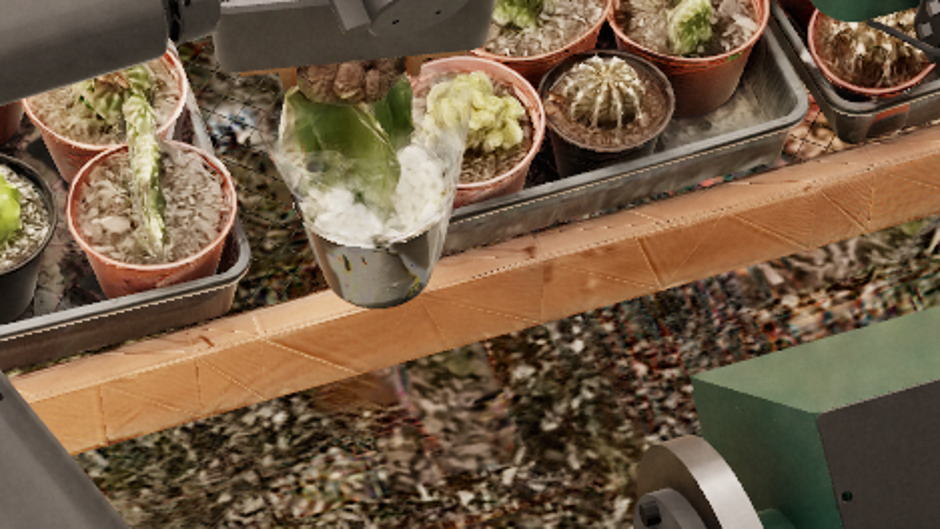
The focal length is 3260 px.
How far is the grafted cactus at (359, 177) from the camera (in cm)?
182.5
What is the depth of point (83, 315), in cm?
187.7
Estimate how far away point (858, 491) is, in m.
1.26
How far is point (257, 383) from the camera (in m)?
1.95
